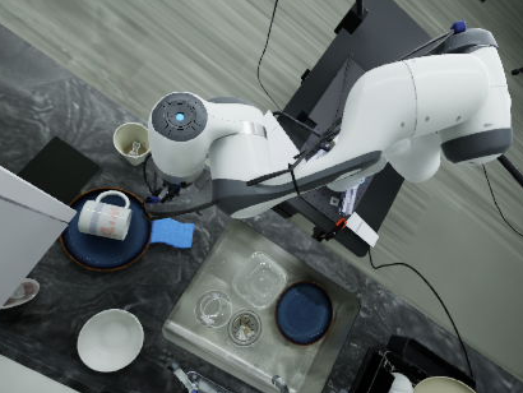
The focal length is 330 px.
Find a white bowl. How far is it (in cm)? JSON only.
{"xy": [98, 336], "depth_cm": 82.0}
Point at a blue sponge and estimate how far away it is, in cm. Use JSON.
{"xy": [181, 239], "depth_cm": 89.9}
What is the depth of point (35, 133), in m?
0.843
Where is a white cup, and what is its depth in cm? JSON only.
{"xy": [98, 217], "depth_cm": 78.4}
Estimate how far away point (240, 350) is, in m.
1.083
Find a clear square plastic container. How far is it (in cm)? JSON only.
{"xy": [263, 269], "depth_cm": 107.1}
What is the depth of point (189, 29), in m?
1.931
